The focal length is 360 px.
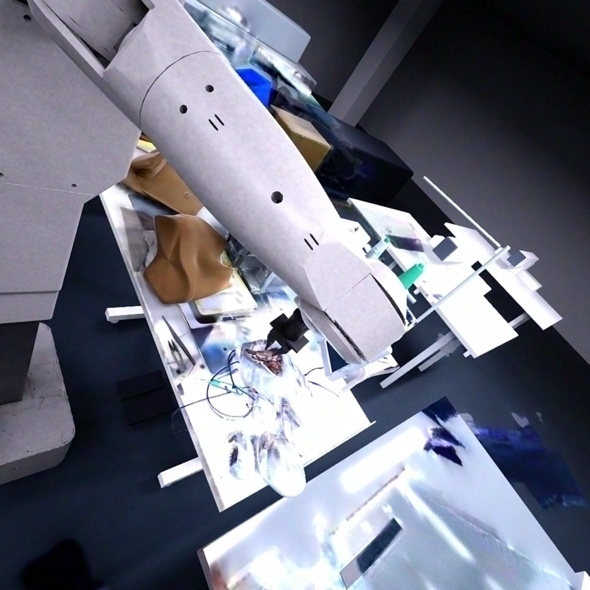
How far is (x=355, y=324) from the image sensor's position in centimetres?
35.9

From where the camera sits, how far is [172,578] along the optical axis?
1.29 meters

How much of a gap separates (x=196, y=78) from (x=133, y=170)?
1088mm

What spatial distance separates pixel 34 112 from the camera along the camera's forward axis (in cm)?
53.1

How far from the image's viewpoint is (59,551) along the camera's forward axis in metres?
1.17

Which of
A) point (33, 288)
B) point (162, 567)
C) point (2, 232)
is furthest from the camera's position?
point (162, 567)

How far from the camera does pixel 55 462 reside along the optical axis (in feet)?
4.06

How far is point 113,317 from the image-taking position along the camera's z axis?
177.0cm

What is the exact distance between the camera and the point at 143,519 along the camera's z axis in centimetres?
135.2

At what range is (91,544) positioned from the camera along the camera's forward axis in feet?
4.02

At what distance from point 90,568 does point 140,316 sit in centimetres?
106.2

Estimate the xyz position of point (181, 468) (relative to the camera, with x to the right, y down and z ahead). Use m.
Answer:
(-0.468, 0.718, 1.476)

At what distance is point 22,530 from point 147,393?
2.017ft

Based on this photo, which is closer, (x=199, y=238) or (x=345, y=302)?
(x=345, y=302)

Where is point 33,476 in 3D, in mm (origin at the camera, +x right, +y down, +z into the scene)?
(-921, 638, 1258)

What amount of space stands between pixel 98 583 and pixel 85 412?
0.60 metres
